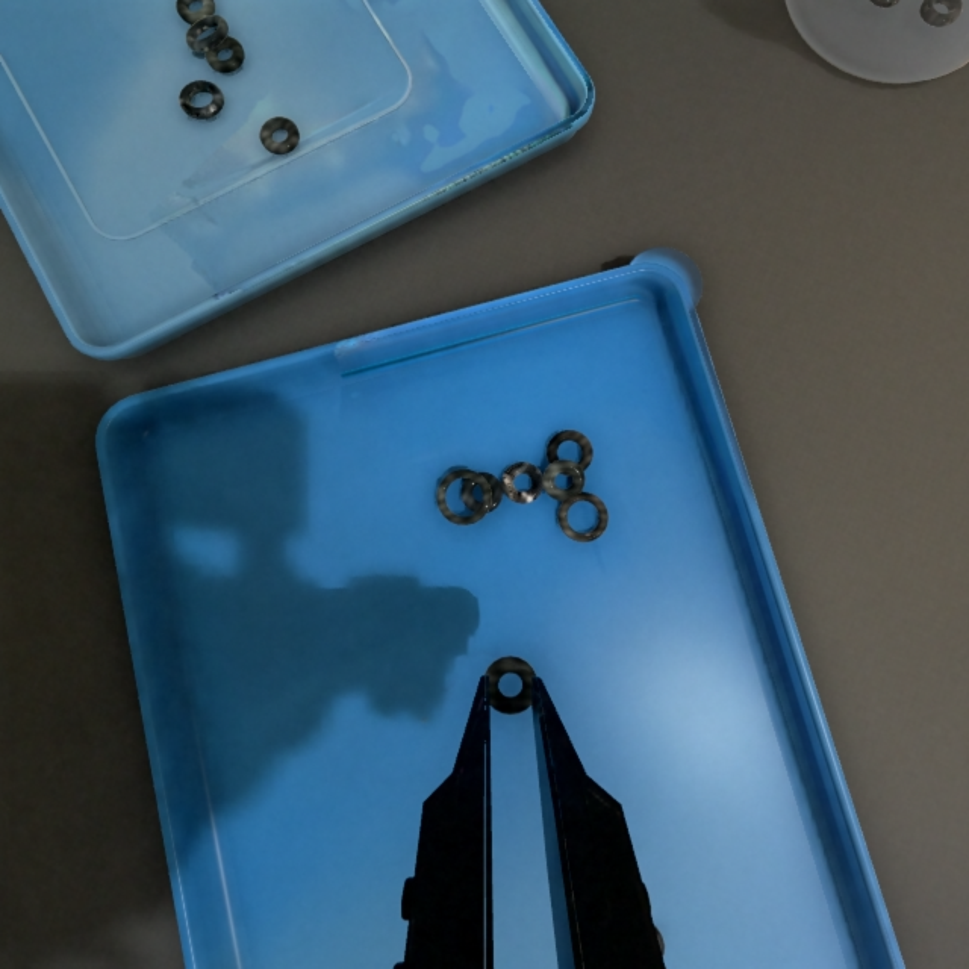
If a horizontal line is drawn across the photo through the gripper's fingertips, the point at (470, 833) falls below it.
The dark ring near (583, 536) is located 5 centimeters from the end effector's fingertips.
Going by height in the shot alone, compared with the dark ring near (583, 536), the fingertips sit lower.
